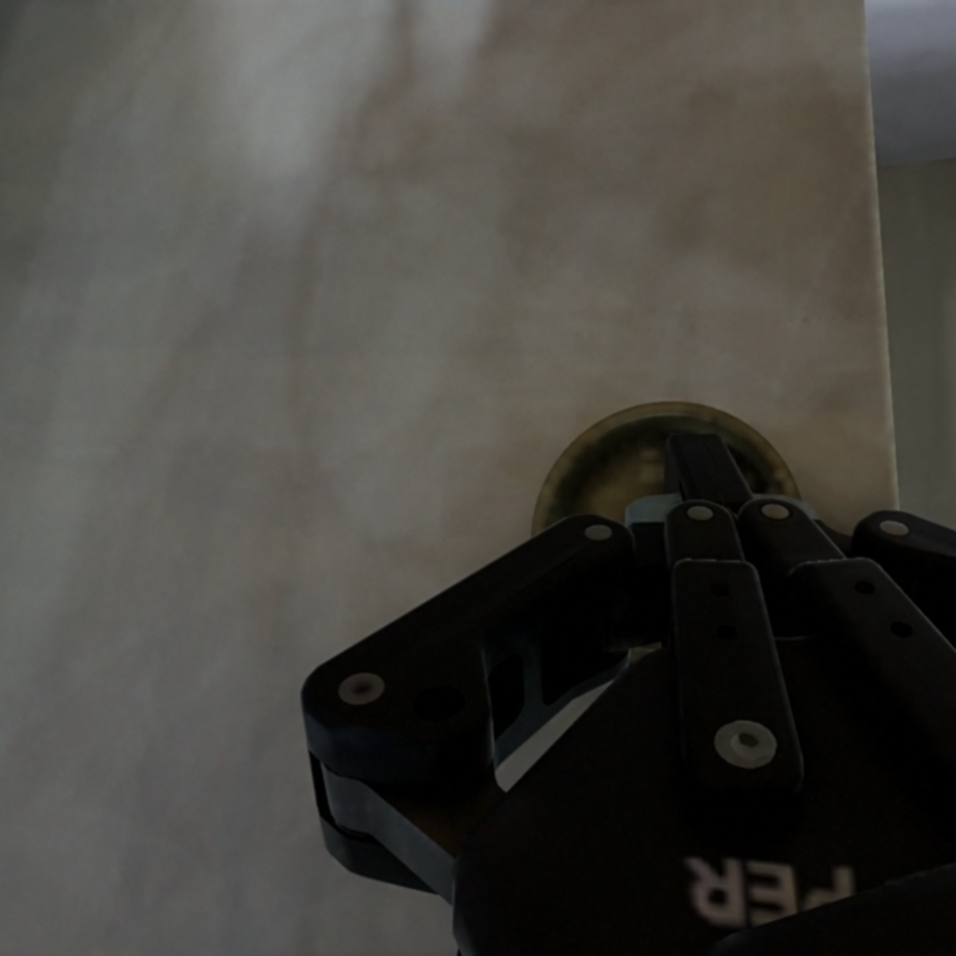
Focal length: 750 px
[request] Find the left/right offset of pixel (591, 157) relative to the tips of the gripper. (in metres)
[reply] 0.020 left
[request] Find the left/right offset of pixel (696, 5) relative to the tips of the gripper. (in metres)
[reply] 0.010 right
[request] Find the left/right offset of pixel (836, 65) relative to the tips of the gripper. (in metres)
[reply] 0.042 right
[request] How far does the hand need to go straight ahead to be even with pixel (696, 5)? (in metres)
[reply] 0.085
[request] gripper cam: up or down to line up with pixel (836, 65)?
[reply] up
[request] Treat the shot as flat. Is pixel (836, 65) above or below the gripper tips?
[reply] above
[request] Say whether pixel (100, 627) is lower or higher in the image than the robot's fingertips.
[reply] lower
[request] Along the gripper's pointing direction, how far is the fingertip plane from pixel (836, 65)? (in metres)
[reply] 0.058
